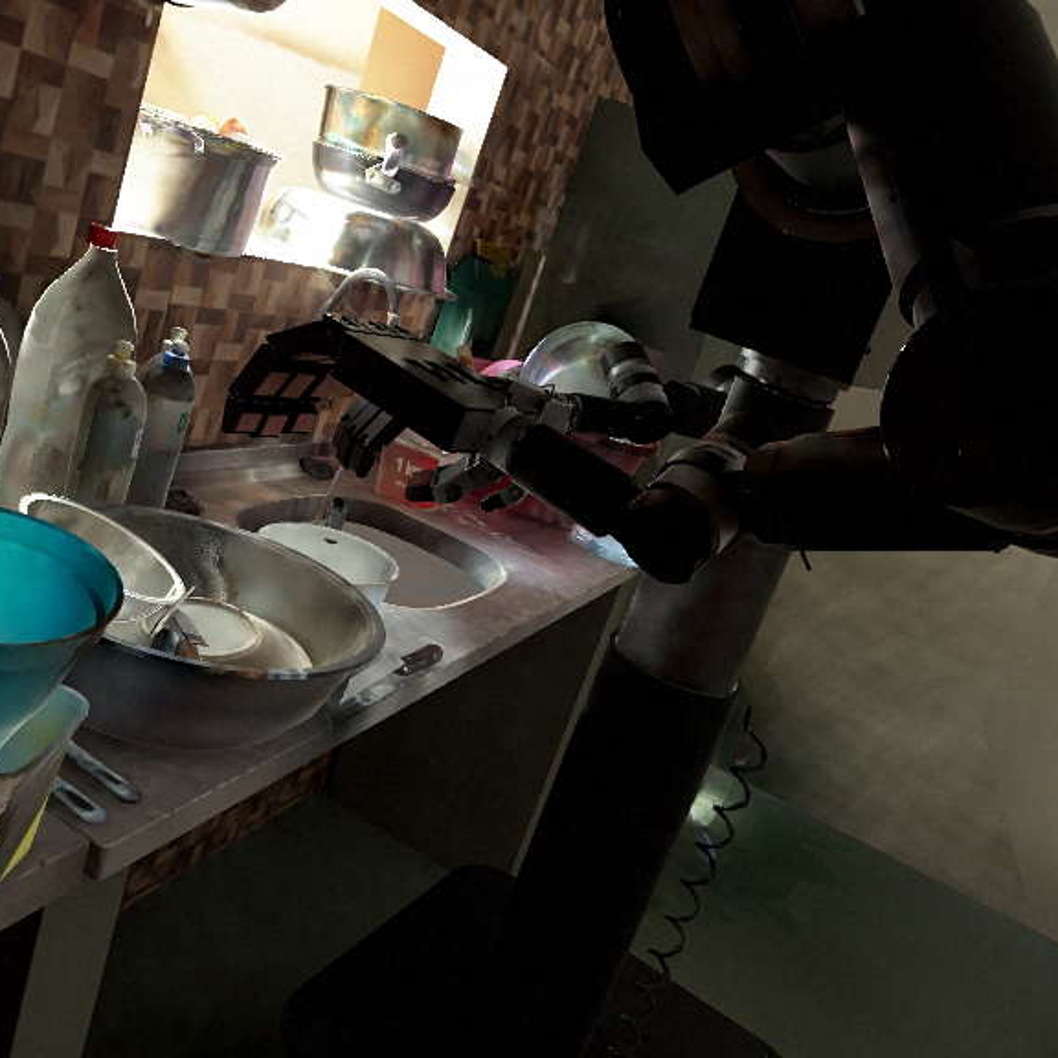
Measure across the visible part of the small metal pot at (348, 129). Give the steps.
Real span ≈ 22.5 cm
Edges: (321, 111), (457, 152)
Span in the image = √((457 − 321)² + (152 − 111)²) = 142 px
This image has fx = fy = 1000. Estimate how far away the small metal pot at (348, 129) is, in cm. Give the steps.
Distance from the camera = focal length × real span ÷ span in the image = 1000 × 22.5 ÷ 142 = 158.5 cm
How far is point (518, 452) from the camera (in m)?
0.731
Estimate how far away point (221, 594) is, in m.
1.069
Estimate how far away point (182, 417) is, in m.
1.106
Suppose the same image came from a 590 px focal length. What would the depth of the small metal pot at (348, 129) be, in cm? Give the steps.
Distance from the camera = focal length × real span ÷ span in the image = 590 × 22.5 ÷ 142 = 93.5 cm
